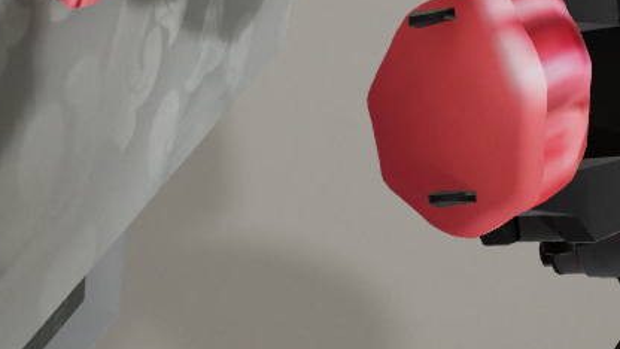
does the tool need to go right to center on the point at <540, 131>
Yes.
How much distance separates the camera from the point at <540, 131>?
16.8 centimeters.
